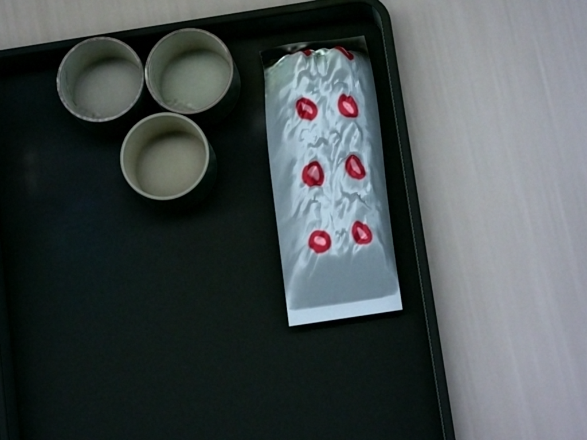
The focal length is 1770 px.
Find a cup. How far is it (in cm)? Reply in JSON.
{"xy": [109, 71], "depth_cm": 116.0}
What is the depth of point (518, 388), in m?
1.10
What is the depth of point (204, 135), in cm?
110.6
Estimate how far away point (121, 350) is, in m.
1.13
